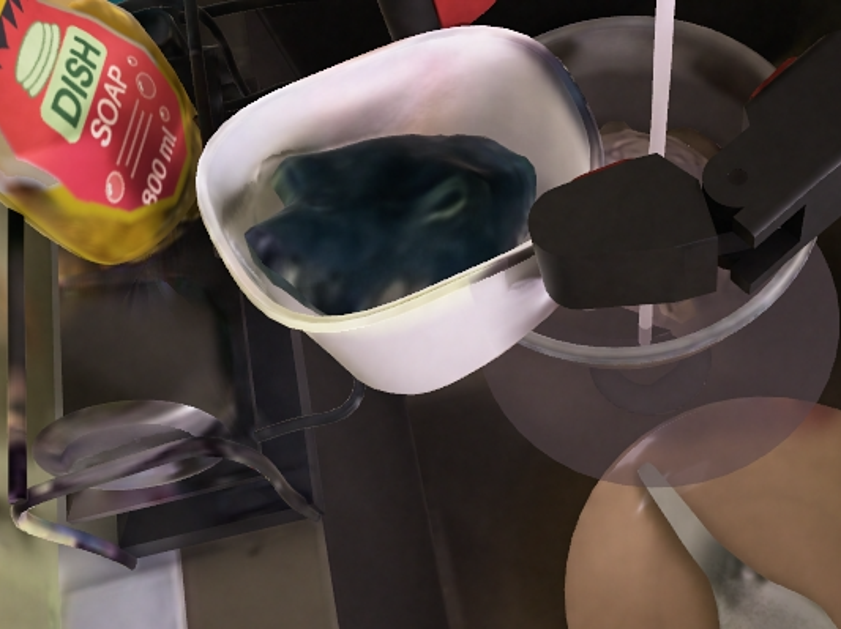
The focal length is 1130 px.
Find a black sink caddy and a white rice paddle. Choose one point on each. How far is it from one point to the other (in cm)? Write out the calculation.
Black sink caddy: at (142, 333), depth ≈ 52.7 cm
White rice paddle: at (742, 607), depth ≈ 68.1 cm
Gap across the image ≈ 35.7 cm
Depth gap = 68.1 - 52.7 = 15.4 cm
Distance = √(gap across the image² + depth gap²) = √(35.7² + 15.4²) = 38.9 cm
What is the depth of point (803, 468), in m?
0.716
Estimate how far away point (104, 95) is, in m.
0.473
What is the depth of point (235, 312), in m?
0.524
